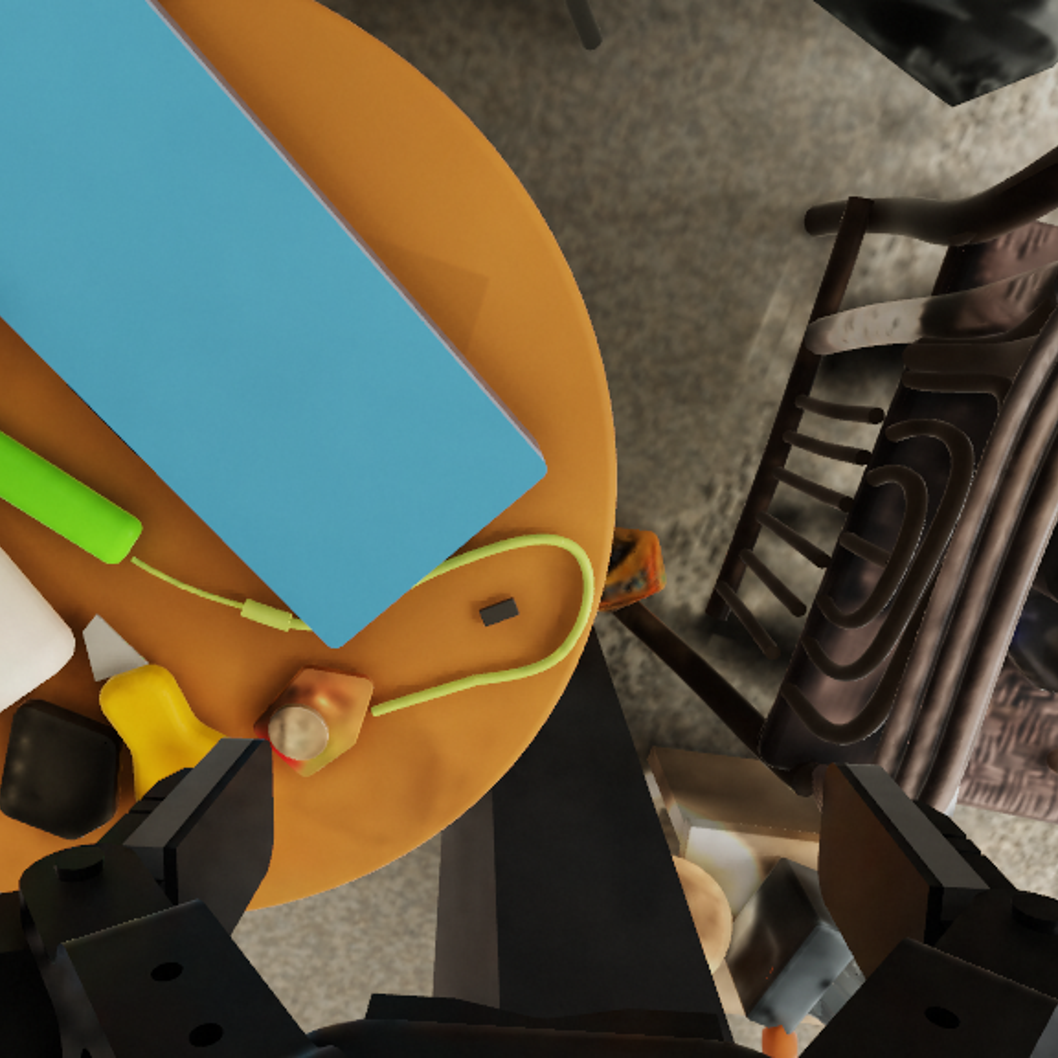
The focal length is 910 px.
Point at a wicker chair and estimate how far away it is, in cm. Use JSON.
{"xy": [952, 504], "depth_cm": 58.8}
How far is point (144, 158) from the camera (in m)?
0.225
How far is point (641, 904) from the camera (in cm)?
60.3
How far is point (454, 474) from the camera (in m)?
0.248
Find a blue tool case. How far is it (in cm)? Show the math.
Location: (54, 171)
Endpoints: (84, 404), (312, 180)
Span in the image = sqrt((312 - 84)**2 + (404 - 180)**2) = 320 px
Actual span ~ 8.4 cm
Depth = focal length * actual span / span in the image = 910 * 8.4 / 320 = 23.9 cm
